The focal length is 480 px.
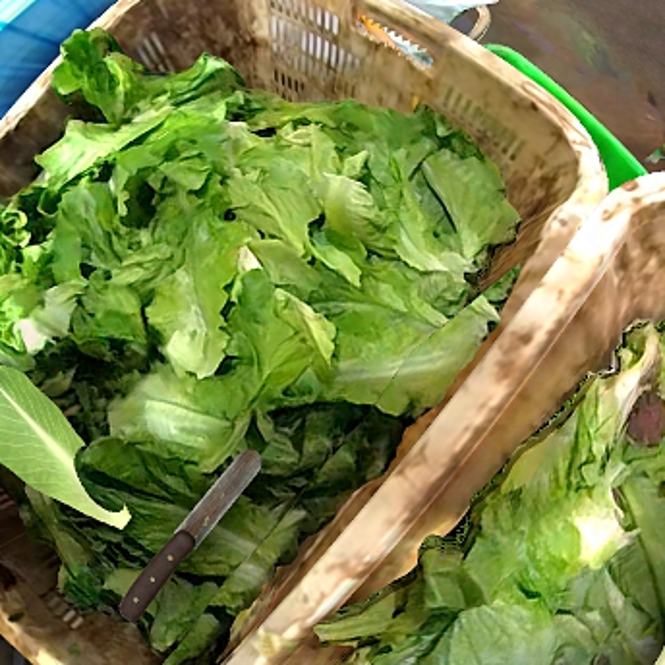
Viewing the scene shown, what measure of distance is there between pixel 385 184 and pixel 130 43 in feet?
1.004

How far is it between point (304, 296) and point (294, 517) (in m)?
0.197

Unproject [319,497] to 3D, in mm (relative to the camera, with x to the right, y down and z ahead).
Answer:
(-6, 77, 213)

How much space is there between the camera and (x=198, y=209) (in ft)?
1.231

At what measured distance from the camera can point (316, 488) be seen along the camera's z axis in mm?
214

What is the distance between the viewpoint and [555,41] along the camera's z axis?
1151 mm

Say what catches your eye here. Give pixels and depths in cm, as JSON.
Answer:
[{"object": "dark handled knife", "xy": [203, 520], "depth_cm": 34.1}]

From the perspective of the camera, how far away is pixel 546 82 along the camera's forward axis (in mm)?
837

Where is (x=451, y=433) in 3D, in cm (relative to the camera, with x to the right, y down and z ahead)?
(5.4, 4.5, 20.5)

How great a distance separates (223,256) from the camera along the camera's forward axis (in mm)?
374

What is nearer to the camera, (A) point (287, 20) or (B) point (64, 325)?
(B) point (64, 325)

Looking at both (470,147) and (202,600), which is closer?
(202,600)

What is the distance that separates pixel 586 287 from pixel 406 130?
0.308 meters

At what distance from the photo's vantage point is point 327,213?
374 mm

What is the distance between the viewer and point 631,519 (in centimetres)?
23.4

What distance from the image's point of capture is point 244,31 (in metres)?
0.518

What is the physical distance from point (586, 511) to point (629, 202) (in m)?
0.174

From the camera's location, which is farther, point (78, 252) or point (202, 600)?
point (78, 252)
